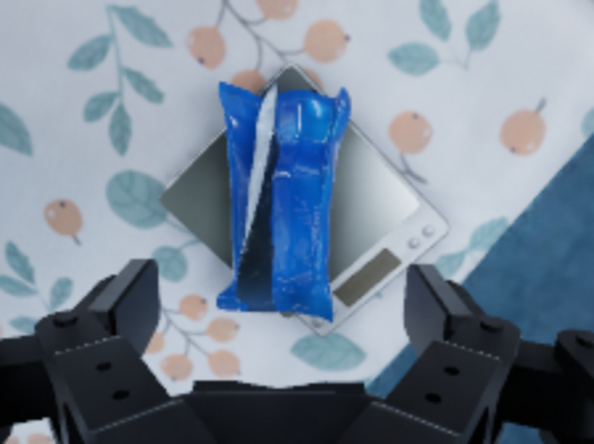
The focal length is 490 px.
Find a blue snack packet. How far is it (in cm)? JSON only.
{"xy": [283, 202], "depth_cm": 23.3}
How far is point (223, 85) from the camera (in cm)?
22.5
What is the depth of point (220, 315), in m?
0.294
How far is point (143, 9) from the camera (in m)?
0.243
